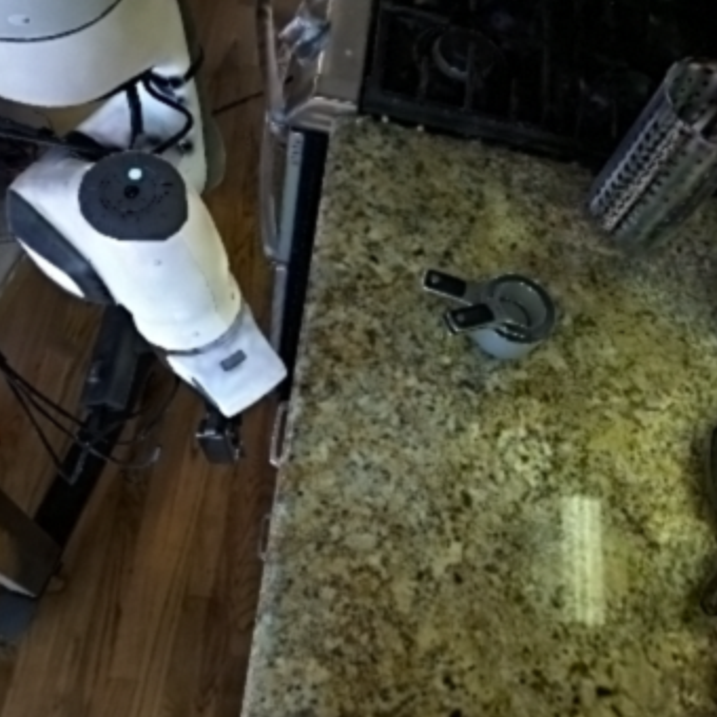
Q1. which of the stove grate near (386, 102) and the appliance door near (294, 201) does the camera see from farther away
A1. The appliance door

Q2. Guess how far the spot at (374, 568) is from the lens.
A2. 648 mm

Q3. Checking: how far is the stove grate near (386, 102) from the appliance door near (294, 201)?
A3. 222 mm

